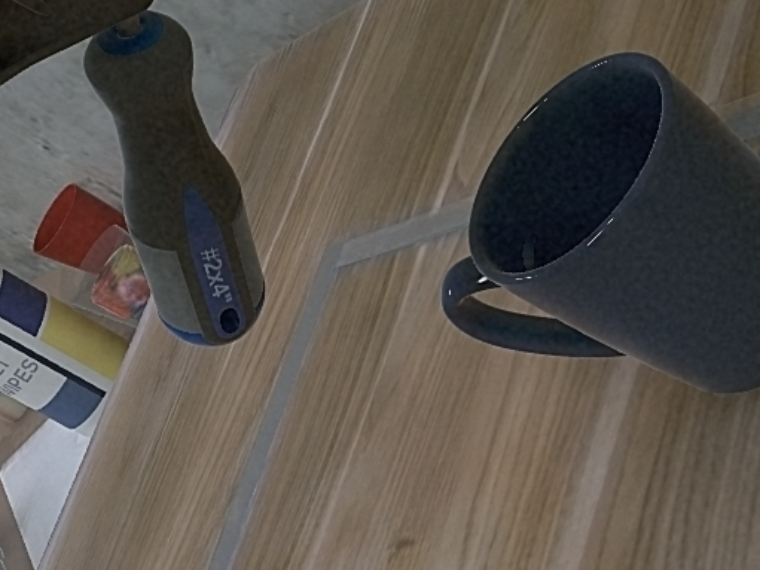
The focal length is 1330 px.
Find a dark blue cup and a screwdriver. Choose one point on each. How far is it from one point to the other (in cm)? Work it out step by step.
Dark blue cup: at (658, 223), depth ≈ 39.6 cm
Screwdriver: at (133, 79), depth ≈ 32.3 cm
Offset in the image plane ≈ 15.6 cm
Depth offset = 39.6 − 32.3 = 7.3 cm
Straight-line distance = √(offset in the image plane² + depth offset²) = √(15.6² + 7.3²) = 17.2 cm
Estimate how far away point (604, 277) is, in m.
0.407
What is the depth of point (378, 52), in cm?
85.4
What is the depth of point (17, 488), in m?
1.426
